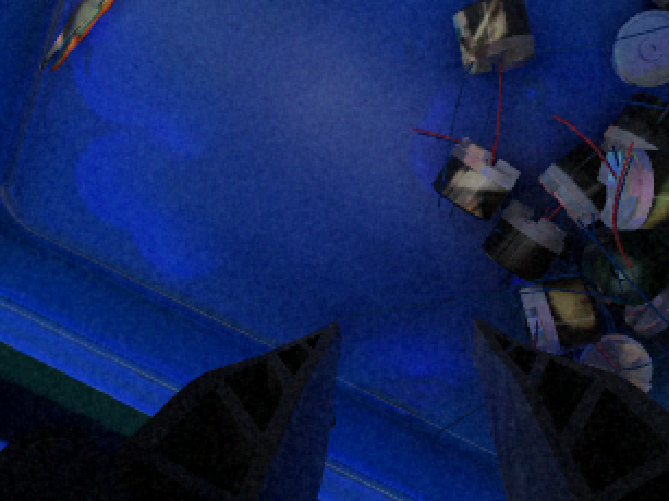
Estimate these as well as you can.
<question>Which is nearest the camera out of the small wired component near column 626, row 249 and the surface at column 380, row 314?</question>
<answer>The small wired component near column 626, row 249.</answer>
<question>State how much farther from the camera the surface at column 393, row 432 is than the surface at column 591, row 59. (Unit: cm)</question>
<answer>2.6 centimeters.</answer>
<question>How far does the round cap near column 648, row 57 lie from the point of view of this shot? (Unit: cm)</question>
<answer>14.9 centimeters.</answer>
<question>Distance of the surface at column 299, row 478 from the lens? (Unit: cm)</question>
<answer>8.1 centimeters.</answer>
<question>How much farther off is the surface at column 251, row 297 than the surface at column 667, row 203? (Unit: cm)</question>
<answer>6.8 centimeters.</answer>
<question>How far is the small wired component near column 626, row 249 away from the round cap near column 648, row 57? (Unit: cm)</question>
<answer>5.4 centimeters.</answer>
